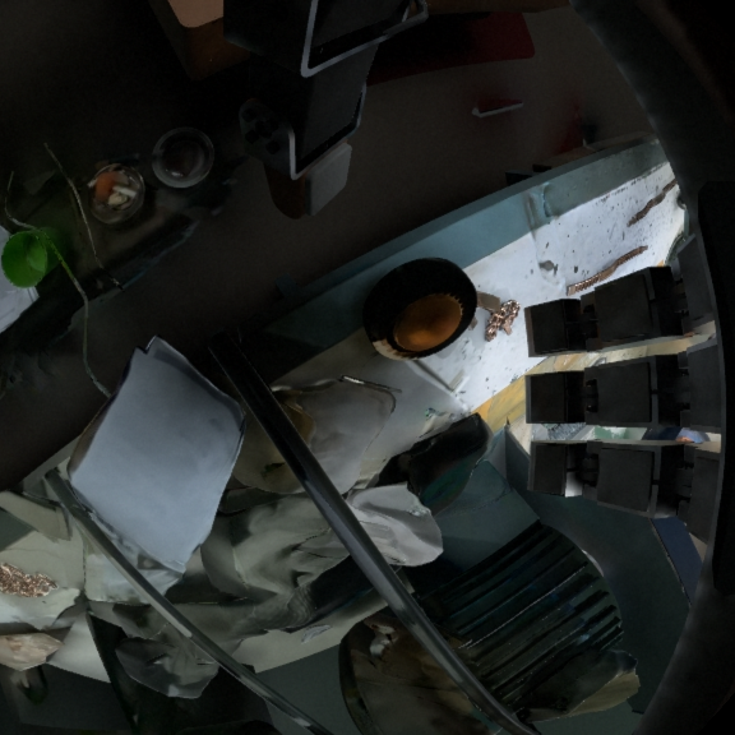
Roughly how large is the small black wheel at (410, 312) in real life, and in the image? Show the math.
Actual span ≈ 7.0 cm
Edges: (366, 334), (472, 282)
Span in pixels = √((472 - 366)² + (334 - 282)²) = 118 px
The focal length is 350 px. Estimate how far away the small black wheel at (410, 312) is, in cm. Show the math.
Depth = focal length × actual span / span in pixels = 350 × 7.0 / 118 = 20.8 cm
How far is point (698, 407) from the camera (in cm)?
7.6
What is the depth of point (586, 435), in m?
0.551
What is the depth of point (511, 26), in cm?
44.2
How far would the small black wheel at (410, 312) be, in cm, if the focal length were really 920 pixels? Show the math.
Depth = focal length × actual span / span in pixels = 920 × 7.0 / 118 = 54.6 cm
